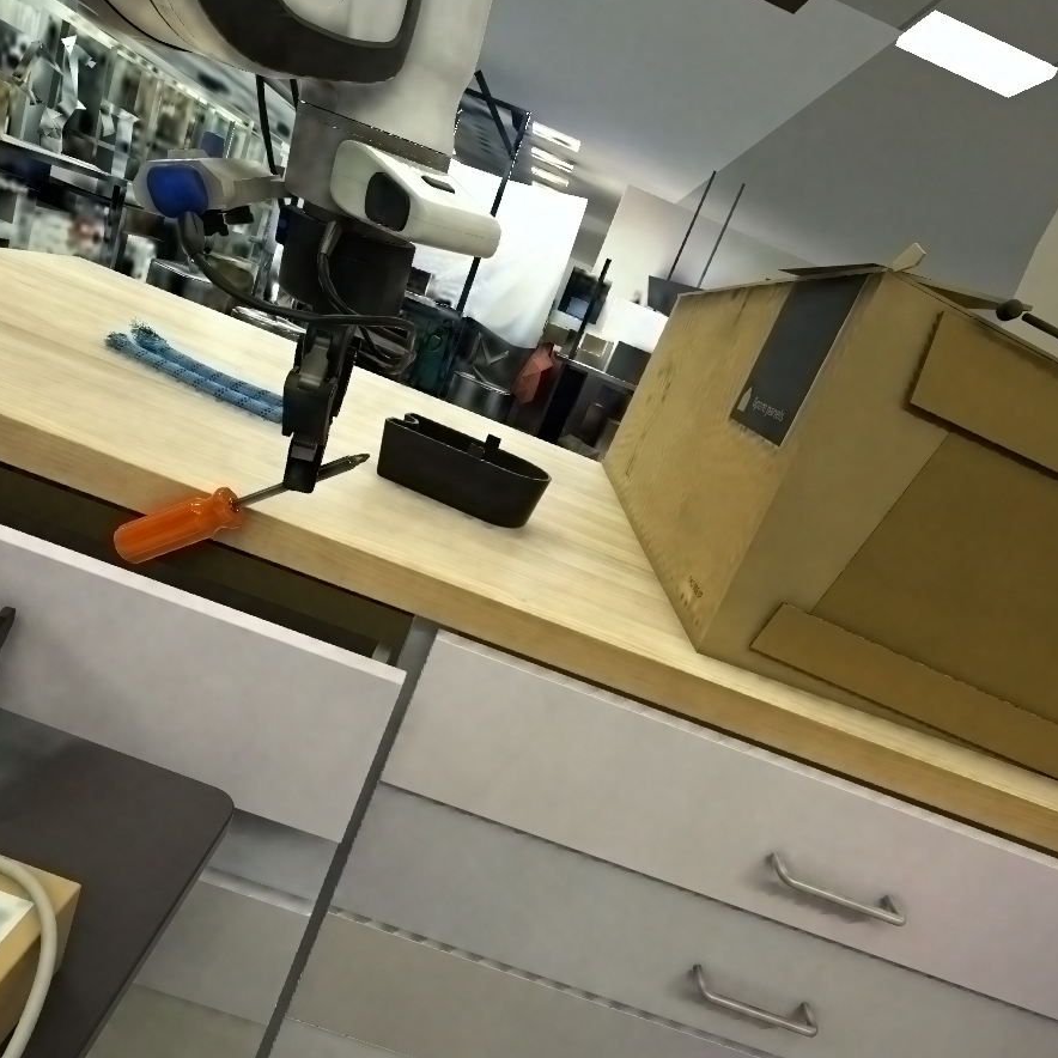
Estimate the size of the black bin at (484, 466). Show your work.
Actual size ≈ 17.0 cm
Opposite edges: (383, 433), (539, 500)
Size in the image = √((539 − 383)² + (500 − 433)²) = 170 px
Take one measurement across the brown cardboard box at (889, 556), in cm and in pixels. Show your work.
Actual size ≈ 35.8 cm
Opposite edges: (837, 702), (984, 293)
Size in the image = √((984 − 837)² + (702 − 293)²) = 435 px
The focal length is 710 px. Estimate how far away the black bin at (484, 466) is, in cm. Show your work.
Distance = focal length × actual size / size in the image = 710 × 17.0 / 170 = 71.0 cm
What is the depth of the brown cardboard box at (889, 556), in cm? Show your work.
Distance = focal length × actual size / size in the image = 710 × 35.8 / 435 = 58.4 cm
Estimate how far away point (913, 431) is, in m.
0.560
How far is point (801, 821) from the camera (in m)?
0.578
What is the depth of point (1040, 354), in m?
0.553
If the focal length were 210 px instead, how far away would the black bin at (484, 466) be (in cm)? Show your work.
Distance = focal length × actual size / size in the image = 210 × 17.0 / 170 = 21.0 cm
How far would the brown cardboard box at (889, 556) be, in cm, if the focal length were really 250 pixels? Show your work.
Distance = focal length × actual size / size in the image = 250 × 35.8 / 435 = 20.6 cm
